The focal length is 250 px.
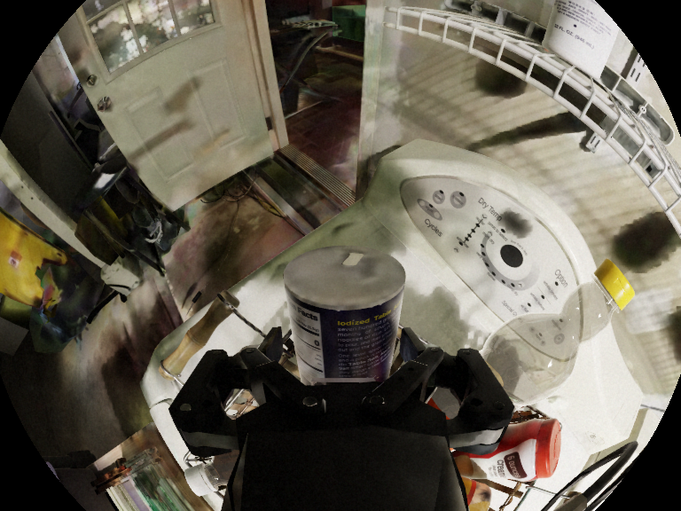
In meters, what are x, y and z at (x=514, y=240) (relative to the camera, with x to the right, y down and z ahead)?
(0.210, -0.018, 0.248)

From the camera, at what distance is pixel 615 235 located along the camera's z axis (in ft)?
0.94

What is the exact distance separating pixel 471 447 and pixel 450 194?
285 millimetres

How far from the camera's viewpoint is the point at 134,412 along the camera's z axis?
2.976 ft

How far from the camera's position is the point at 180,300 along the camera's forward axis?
125.8cm

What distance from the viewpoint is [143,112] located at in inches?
30.76

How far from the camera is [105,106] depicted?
58.5 centimetres

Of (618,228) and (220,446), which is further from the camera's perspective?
(618,228)

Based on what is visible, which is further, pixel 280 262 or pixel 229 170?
pixel 229 170

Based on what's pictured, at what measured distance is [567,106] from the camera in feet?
0.33

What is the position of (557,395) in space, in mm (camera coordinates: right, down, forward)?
(330, 213, 231)

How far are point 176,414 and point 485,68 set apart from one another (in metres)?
0.62

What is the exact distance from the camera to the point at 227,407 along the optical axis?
18.2 centimetres

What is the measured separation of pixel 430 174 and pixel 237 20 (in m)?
1.23

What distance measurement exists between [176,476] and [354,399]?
561 millimetres

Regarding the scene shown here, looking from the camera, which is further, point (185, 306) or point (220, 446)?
point (185, 306)

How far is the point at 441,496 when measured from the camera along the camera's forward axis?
3.0 cm
